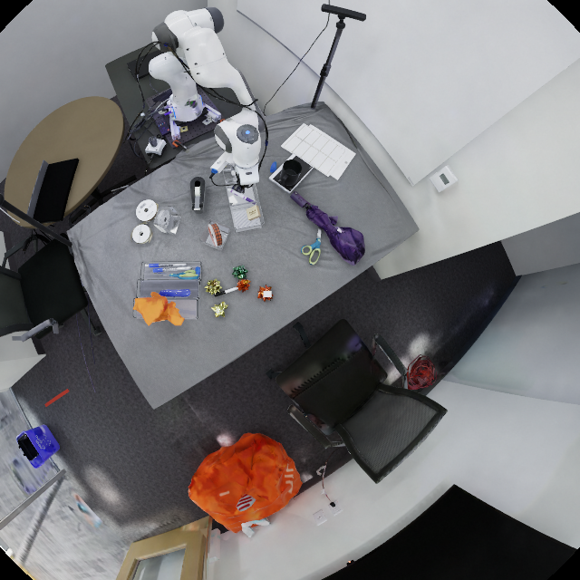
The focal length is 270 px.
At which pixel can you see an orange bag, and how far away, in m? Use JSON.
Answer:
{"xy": [265, 466], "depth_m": 1.360}

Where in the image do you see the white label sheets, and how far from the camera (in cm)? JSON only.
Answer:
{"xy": [324, 148], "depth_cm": 121.4}

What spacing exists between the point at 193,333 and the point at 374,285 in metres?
1.417

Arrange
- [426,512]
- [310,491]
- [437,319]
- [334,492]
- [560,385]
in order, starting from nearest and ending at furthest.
[426,512] < [560,385] < [334,492] < [310,491] < [437,319]

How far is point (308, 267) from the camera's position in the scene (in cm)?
112.4

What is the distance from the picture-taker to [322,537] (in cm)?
106.3

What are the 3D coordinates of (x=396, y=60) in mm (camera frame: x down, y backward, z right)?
(-932, -738, 432)

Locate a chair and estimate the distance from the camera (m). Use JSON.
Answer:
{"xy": [377, 437], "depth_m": 1.068}

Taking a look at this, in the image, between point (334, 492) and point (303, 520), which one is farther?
point (334, 492)

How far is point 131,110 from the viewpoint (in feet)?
3.463

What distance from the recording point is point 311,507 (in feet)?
4.488

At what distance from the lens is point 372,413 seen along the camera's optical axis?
4.105 ft

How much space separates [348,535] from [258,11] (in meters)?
3.195

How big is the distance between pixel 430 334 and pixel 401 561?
1.738 meters

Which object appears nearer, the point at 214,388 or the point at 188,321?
the point at 188,321

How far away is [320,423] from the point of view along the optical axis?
1.307 metres

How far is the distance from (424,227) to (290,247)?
0.708 m

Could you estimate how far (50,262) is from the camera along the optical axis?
1.123 m

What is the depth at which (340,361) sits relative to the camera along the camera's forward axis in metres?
1.369

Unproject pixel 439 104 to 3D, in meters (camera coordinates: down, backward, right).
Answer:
(-0.710, -0.738, 0.571)

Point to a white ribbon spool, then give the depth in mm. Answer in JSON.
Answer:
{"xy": [149, 217], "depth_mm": 1003}
